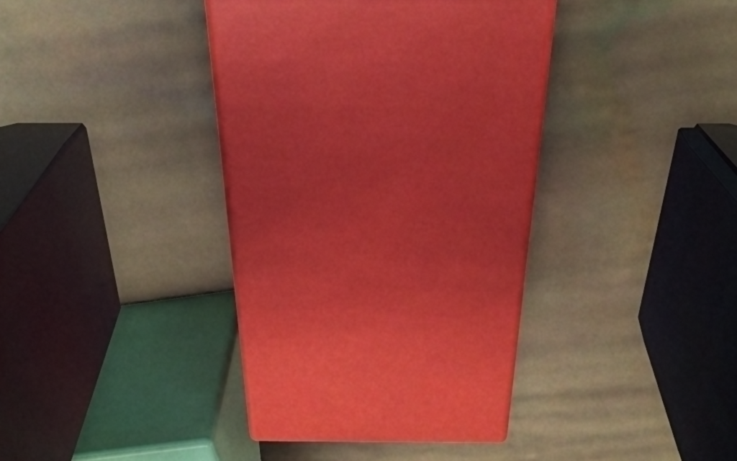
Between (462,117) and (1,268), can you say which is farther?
(462,117)

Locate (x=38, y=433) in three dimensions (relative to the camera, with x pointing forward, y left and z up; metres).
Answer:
(0.066, 0.025, -0.015)

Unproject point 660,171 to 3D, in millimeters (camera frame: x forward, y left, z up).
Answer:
(116, -38, 8)

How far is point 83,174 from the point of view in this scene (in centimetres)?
7.7

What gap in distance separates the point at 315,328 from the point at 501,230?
2.2 centimetres

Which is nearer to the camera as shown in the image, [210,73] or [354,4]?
[354,4]

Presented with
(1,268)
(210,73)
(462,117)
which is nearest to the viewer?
(1,268)

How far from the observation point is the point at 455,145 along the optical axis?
0.082 meters

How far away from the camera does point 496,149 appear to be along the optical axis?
0.268 ft

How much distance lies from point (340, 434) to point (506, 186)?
3.7 cm

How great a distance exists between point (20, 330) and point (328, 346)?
0.038 metres

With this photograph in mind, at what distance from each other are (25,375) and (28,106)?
58 mm

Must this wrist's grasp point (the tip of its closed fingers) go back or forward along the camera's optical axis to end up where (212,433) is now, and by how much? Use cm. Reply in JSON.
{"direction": "forward", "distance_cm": 2.1}

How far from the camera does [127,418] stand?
4.25 inches

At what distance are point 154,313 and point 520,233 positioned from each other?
0.061m

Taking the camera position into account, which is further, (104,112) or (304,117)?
(104,112)

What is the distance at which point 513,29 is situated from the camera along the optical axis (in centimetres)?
7.6

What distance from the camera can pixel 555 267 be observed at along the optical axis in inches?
4.92

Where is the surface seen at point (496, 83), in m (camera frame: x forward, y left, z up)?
(0.078, -0.011, 0.013)

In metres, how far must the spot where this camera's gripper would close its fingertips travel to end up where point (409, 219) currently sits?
0.006

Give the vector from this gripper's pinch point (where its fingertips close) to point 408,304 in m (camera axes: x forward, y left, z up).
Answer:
(0.009, -0.003, -0.005)

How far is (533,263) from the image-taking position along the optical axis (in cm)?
12.5

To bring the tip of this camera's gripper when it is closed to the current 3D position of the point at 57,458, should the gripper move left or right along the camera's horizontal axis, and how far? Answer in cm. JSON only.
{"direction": "left", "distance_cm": 2.5}

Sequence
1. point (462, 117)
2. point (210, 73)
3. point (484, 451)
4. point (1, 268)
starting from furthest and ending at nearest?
point (484, 451) → point (210, 73) → point (462, 117) → point (1, 268)

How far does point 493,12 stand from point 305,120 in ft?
0.063

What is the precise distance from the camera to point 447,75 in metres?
0.078

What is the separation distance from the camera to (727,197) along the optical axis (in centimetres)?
6.6
